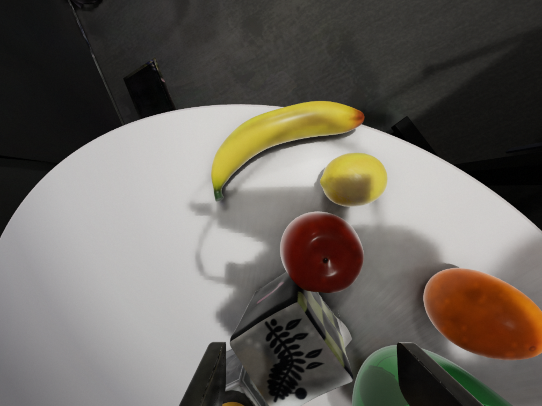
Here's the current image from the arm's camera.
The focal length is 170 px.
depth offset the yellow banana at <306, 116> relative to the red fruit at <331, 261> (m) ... 0.02
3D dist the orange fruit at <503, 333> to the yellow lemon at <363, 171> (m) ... 0.15
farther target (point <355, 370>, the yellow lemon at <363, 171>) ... point <355, 370>
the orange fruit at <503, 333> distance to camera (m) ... 0.13
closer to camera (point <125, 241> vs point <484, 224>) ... point <484, 224>
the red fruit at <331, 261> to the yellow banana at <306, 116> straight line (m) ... 0.13
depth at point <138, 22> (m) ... 1.00
